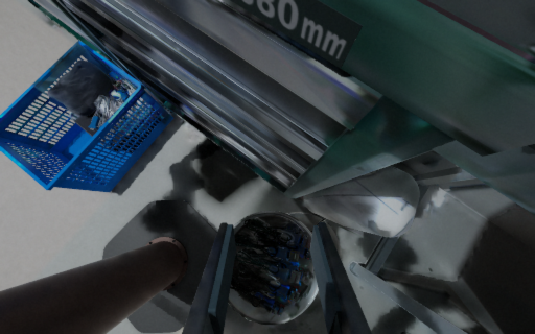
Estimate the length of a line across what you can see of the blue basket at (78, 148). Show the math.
Real span ≈ 48.6 cm
Edges: (33, 178), (125, 72)
Apparent span = √((125 - 33)² + (178 - 72)²) = 140 px
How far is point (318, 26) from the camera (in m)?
0.09
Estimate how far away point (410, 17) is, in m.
0.07
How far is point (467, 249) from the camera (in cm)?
87.8
